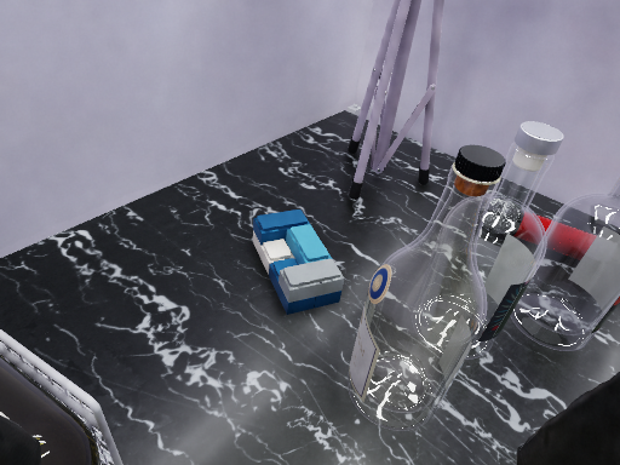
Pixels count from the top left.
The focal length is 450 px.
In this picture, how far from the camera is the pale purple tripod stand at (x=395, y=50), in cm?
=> 57.4 cm
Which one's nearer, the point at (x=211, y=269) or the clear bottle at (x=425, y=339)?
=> the clear bottle at (x=425, y=339)
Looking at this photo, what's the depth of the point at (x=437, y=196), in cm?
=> 71.3 cm
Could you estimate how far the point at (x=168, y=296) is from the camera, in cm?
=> 49.6 cm
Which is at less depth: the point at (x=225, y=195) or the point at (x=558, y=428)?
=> the point at (x=558, y=428)
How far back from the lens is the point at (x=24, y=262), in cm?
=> 51.2 cm
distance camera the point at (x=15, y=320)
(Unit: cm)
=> 45.0 cm
